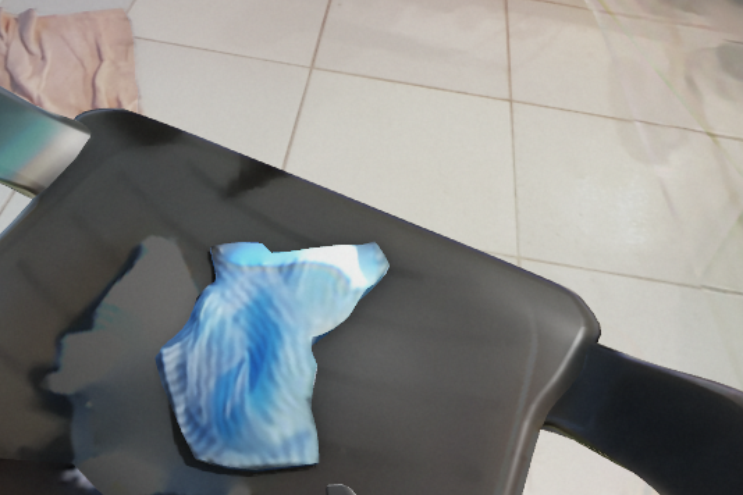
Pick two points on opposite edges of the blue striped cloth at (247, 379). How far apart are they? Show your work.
Real span ≈ 14.6 cm
Edge pixels: (216, 465), (294, 250)
Span in pixels = √((294 - 216)² + (465 - 250)²) = 229 px
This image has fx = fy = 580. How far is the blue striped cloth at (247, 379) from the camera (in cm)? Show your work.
Depth = focal length × real span / span in pixels = 580 × 14.6 / 229 = 37.0 cm
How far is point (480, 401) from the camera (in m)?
0.365
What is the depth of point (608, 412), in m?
0.338
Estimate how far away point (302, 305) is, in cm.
36.5
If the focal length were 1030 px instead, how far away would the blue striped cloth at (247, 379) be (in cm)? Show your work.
Depth = focal length × real span / span in pixels = 1030 × 14.6 / 229 = 65.7 cm
